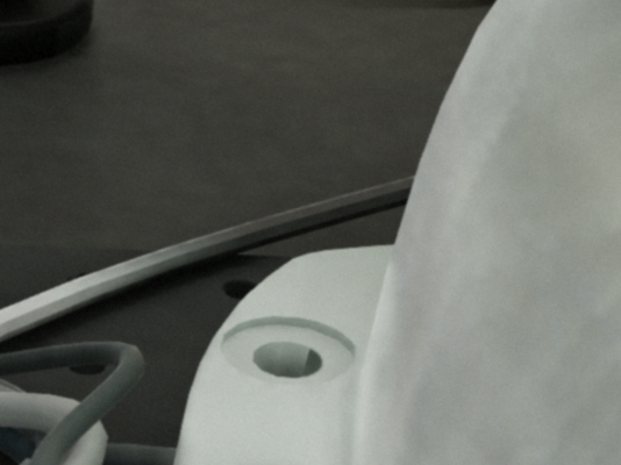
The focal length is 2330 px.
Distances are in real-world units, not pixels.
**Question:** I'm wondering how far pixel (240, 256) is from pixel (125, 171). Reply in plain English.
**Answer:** Best guess: 6.8 cm.

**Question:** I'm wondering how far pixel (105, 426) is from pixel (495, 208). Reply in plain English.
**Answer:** Best guess: 12.6 cm.

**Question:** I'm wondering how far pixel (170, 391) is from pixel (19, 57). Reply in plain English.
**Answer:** Best guess: 15.7 cm.

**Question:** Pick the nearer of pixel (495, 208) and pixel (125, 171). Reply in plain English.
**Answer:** Should be pixel (495, 208).

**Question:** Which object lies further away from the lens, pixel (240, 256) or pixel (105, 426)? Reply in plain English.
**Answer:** Pixel (240, 256) is farther.

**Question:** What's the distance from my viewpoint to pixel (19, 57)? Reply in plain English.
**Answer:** 48.9 cm from the camera.

